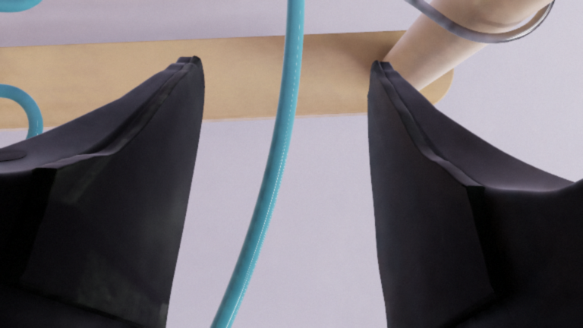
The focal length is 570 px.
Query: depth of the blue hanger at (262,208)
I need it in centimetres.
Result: I'd say 16.6 cm.
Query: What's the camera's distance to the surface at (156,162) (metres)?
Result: The depth is 0.109 m.
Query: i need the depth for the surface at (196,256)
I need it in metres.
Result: The surface at (196,256) sits about 0.504 m away.
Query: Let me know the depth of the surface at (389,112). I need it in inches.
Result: Estimated at 4.5 in.
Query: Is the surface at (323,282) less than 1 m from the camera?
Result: yes
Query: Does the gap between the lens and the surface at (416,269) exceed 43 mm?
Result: yes
